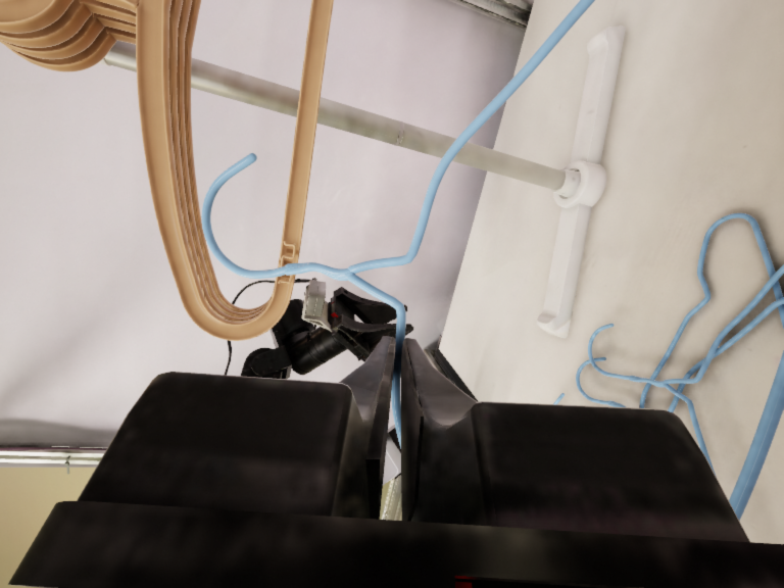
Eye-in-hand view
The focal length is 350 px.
Question: What's the distance from my viewpoint to the beige hanger at 178,244? Use inches.
Answer: 9.4 in

Question: Quick one: lateral offset from the jaws to the clothes rack at 582,188? Use inches.
Answer: 8.1 in right

Question: How far ahead of the fingertips, in the direction they point, is the clothes rack at 582,188? Use inches.
Answer: 11.9 in

